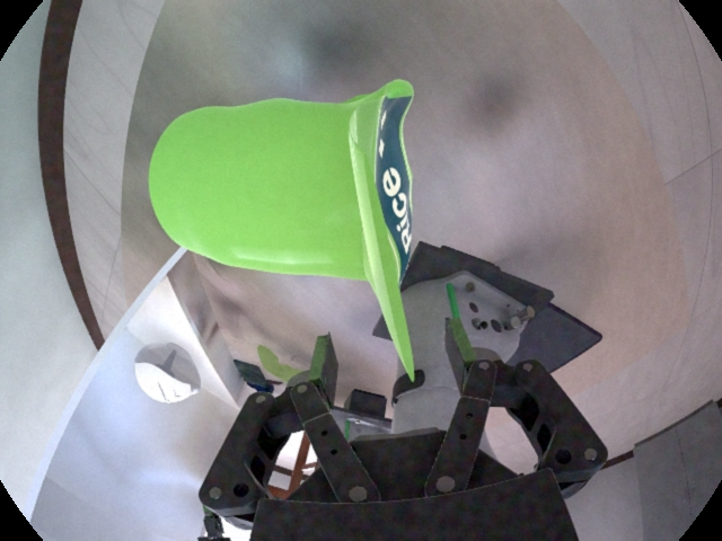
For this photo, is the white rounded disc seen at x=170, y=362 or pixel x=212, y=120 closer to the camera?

pixel x=212, y=120

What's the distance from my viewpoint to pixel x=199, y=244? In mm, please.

318

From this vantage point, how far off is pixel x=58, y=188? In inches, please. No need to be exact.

19

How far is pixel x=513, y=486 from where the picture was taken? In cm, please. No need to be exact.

3

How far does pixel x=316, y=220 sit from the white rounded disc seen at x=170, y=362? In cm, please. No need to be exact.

64

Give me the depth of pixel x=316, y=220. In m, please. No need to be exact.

0.28

